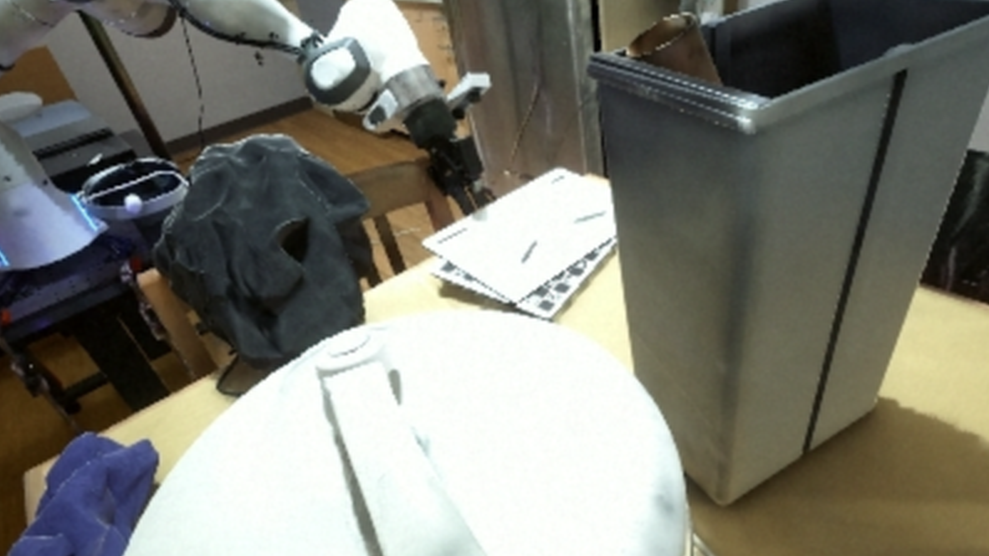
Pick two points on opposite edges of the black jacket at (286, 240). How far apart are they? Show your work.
True size ≈ 28.3 cm
Opposite edges: (178, 295), (367, 199)
Size in pixels = √((367 − 178)² + (295 − 199)²) = 212 px
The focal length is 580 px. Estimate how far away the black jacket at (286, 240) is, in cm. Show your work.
Depth = focal length × true size ÷ size in pixels = 580 × 28.3 ÷ 212 = 77.4 cm
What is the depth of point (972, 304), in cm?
64.6
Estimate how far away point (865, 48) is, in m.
0.43
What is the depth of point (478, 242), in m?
0.85
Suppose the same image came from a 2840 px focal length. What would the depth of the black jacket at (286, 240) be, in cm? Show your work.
Depth = focal length × true size ÷ size in pixels = 2840 × 28.3 ÷ 212 = 379.1 cm
